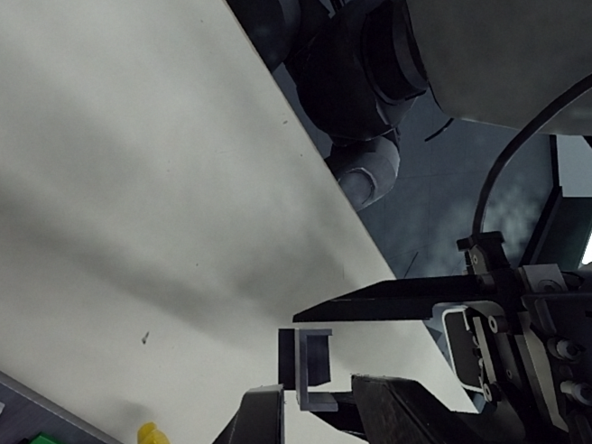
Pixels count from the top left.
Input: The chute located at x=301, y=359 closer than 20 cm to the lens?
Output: yes
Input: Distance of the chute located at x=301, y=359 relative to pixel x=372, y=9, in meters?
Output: around 0.321 m
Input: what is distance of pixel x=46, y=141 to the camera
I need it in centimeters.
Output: around 10.6 cm
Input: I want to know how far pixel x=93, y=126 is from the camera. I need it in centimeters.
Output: around 11.5 cm
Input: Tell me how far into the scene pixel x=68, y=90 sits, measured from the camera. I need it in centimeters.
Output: around 10.9 cm
